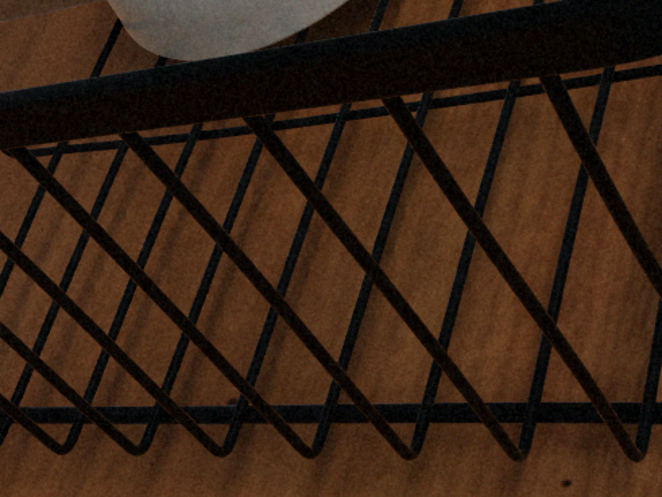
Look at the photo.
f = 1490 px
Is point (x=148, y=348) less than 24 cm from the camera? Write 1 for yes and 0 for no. 0
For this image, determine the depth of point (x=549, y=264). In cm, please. 38.8 cm
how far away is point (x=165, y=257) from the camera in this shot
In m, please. 0.463 m
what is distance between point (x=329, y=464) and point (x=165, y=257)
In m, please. 0.110 m
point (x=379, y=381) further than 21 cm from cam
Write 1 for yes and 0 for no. 1
